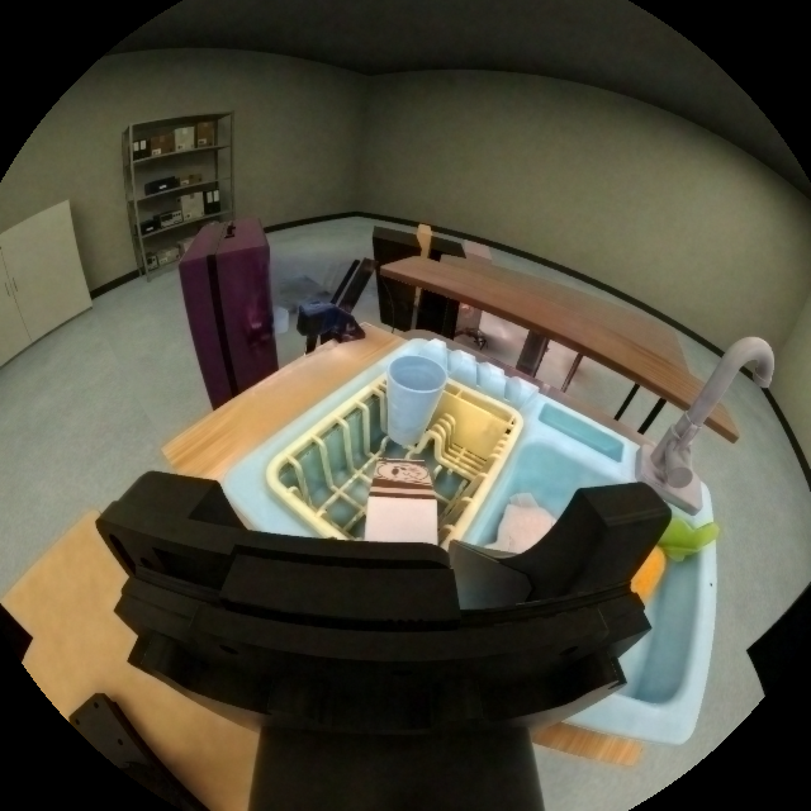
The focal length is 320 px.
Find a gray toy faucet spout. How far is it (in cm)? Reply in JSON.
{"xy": [727, 371], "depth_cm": 15.5}
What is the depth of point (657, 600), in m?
0.189
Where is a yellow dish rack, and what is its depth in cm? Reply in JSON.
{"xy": [482, 436], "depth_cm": 27.7}
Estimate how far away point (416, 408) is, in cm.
24.3
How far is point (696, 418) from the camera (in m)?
0.189
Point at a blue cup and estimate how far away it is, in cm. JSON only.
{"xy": [422, 393], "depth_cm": 23.0}
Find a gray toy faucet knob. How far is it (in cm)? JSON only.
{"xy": [676, 466], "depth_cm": 18.3}
